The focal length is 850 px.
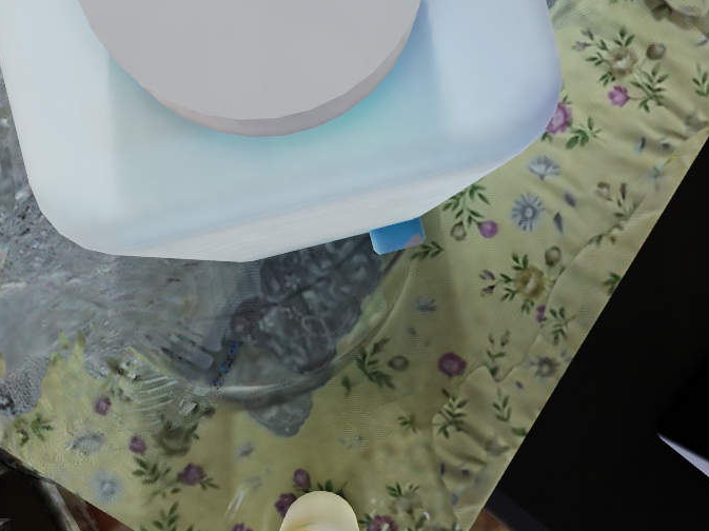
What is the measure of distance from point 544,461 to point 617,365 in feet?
0.507

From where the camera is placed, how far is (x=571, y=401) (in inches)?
42.66

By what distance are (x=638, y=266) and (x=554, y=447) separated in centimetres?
25.4

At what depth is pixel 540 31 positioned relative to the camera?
0.850 ft

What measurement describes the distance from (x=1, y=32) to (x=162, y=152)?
62 millimetres

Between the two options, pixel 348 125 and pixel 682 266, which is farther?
pixel 682 266

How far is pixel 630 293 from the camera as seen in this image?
1085 millimetres

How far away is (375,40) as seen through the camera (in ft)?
0.733

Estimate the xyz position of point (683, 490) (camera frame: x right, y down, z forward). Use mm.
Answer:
(417, 285, 1086)

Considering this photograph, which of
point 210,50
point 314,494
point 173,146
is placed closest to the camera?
point 210,50

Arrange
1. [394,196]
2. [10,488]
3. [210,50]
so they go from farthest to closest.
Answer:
[10,488]
[394,196]
[210,50]

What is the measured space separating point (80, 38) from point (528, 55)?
0.443 ft

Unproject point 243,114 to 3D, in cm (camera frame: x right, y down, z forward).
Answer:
(-2.9, -4.0, 22.3)

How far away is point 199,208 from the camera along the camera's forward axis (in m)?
0.257

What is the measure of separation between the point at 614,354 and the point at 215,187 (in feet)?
3.016

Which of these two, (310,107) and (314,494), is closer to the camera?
(310,107)

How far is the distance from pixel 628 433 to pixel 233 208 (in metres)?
0.940

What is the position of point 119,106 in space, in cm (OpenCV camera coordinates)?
(-7.1, -4.8, 25.5)

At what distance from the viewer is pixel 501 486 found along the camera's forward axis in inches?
42.59

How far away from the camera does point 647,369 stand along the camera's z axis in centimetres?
108.6

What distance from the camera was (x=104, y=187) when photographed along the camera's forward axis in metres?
0.255

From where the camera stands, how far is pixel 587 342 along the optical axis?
3.557 feet
